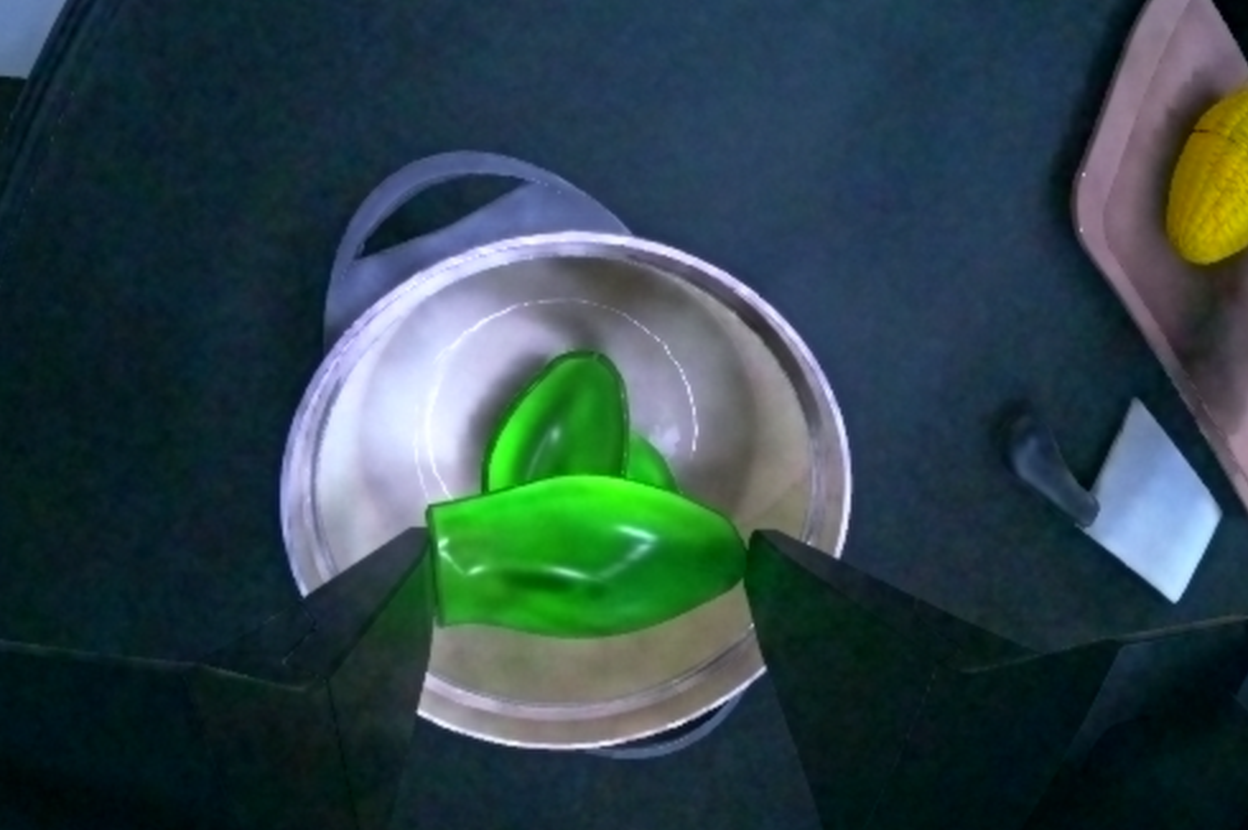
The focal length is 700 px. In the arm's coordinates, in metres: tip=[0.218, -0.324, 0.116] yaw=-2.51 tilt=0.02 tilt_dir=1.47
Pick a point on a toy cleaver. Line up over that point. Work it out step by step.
Toy cleaver: at (1142, 469)
Where the gripper would land: (563, 424)
Gap right in the picture ~ 0.217 m
Gap up in the picture ~ -0.010 m
Picture right, in the arm's axes = (cos(yaw), sin(yaw)) = (cos(-2.51), sin(-2.51)) = (-0.807, -0.590)
Picture up, in the arm's axes = (-sin(yaw), cos(yaw)) = (0.590, -0.807)
Move = gap right * picture right + gap up * picture up = 0.217 * (-0.807, -0.590) + (-0.010) * (0.590, -0.807) = (-0.181, -0.120) m
Goal = tip + move = (0.218, -0.324) + (-0.181, -0.120) = (0.037, -0.444) m
Length of the move = sqrt((-0.181)**2 + (-0.120)**2) = 0.217 m
Lined up before moving (within 0.02 m)? 0.217 >= 0.02, so no
